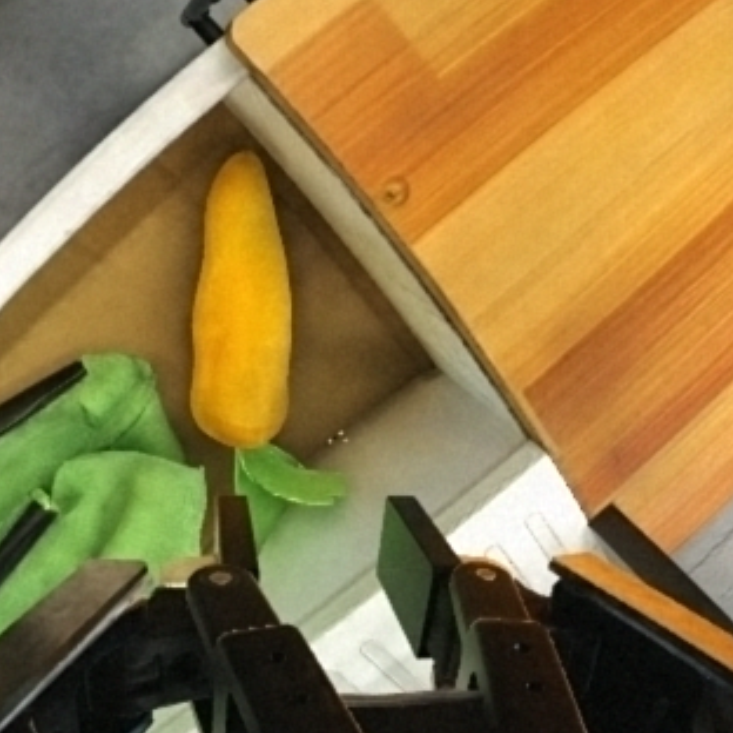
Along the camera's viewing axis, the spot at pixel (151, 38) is 66.3 cm out.
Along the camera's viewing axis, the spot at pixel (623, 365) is 23.8 cm out.
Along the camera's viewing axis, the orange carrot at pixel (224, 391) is 25.1 cm out.
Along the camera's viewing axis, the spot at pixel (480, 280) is 21.2 cm out.
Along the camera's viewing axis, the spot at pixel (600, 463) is 24.8 cm out.
